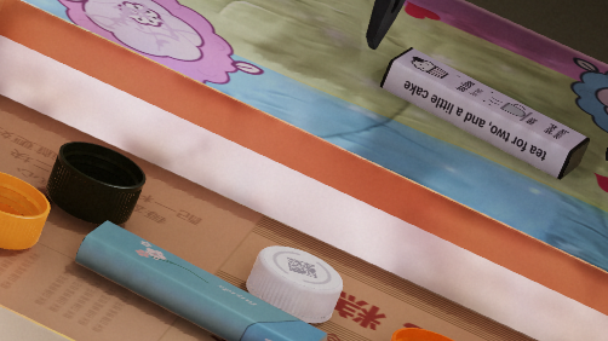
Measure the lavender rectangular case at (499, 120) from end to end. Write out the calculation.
Real span ≈ 8.2 cm
Endpoints: (388, 63), (580, 162)
Apparent span = √((580 − 388)² + (162 − 63)²) = 216 px
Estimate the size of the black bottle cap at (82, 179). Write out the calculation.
Real span ≈ 3.0 cm
Endpoints: (52, 168), (137, 199)
Apparent span = √((137 − 52)² + (199 − 168)²) = 90 px
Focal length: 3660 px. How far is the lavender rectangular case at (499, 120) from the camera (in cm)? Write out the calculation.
Distance from the camera = focal length × real span ÷ apparent span = 3660 × 8.2 ÷ 216 = 138.9 cm
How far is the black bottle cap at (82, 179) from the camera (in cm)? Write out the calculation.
Distance from the camera = focal length × real span ÷ apparent span = 3660 × 3.0 ÷ 90 = 122.0 cm
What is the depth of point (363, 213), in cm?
125.3
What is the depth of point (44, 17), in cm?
126.3
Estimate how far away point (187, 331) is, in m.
1.16
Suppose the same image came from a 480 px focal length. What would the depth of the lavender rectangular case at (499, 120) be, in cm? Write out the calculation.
Distance from the camera = focal length × real span ÷ apparent span = 480 × 8.2 ÷ 216 = 18.2 cm
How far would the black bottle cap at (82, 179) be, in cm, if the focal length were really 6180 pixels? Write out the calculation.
Distance from the camera = focal length × real span ÷ apparent span = 6180 × 3.0 ÷ 90 = 206.0 cm
